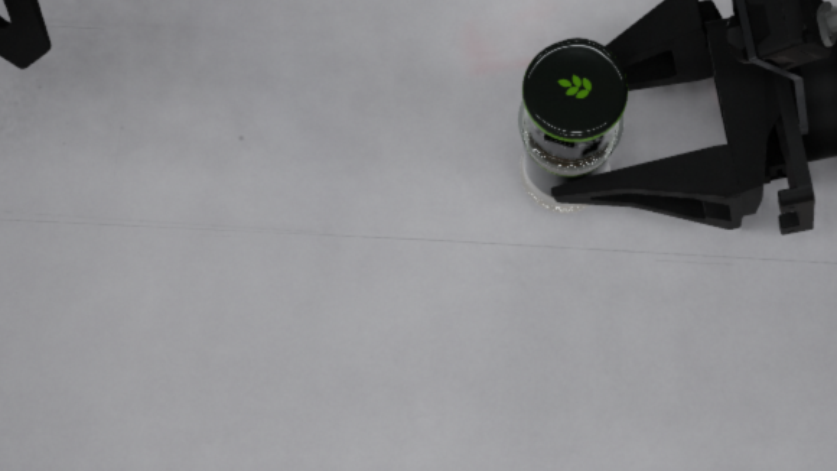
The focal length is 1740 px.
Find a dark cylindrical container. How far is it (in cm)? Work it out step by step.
Location: (570, 74)
Edge pixels: (518, 120), (623, 131)
Span in the image = √((623 - 518)² + (131 - 120)²) = 106 px
True span ≈ 4.2 cm
Depth = focal length × true span / span in the image = 1740 × 4.2 / 106 = 68.9 cm
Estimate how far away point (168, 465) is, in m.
0.748
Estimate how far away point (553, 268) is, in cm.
76.9
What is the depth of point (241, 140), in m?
0.790
